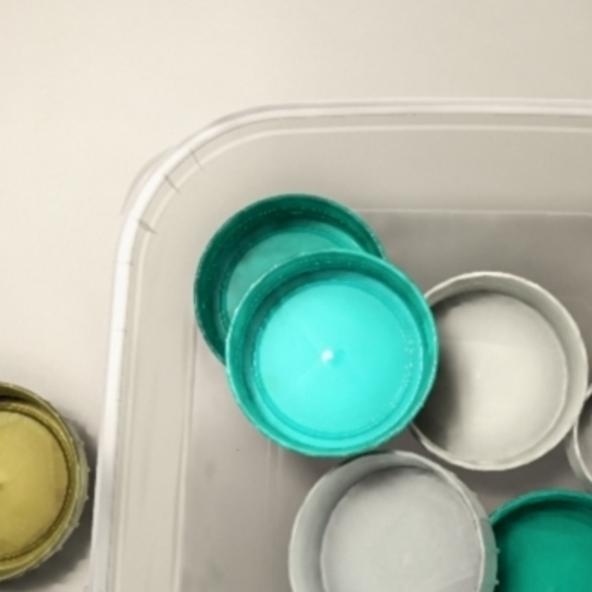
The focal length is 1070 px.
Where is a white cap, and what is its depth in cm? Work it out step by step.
Pixel: (406, 591)
Edge pixels: (288, 558), (496, 558)
Size in the image = 496 - 288 = 208 px
Physical size ≈ 4.1 cm
Distance from the camera = focal length · physical size / size in the image = 1070 · 4.1 / 208 = 21.1 cm
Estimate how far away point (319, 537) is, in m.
0.22
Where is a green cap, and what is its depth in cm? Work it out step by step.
Pixel: (337, 317)
Edge pixels: (225, 352), (438, 352)
Size in the image = 438 - 225 = 213 px
Physical size ≈ 4.1 cm
Distance from the camera = focal length · physical size / size in the image = 1070 · 4.1 / 213 = 20.6 cm
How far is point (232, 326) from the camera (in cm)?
20.7
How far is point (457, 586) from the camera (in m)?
0.20
